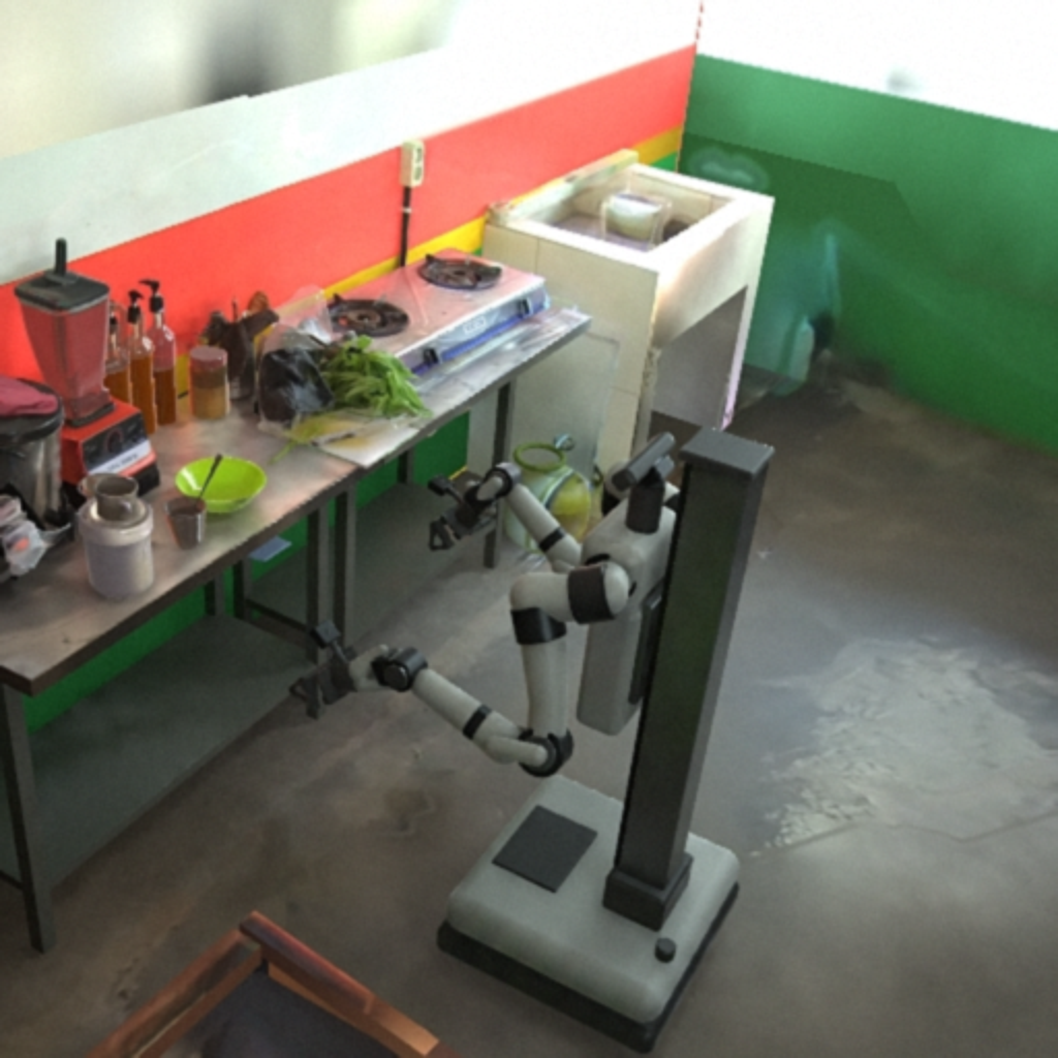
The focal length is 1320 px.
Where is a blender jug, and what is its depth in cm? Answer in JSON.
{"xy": [75, 370], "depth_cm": 250.0}
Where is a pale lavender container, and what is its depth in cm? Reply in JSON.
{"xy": [102, 565], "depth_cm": 233.1}
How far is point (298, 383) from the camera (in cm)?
296.1
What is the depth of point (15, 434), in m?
2.30
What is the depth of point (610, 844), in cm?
278.4
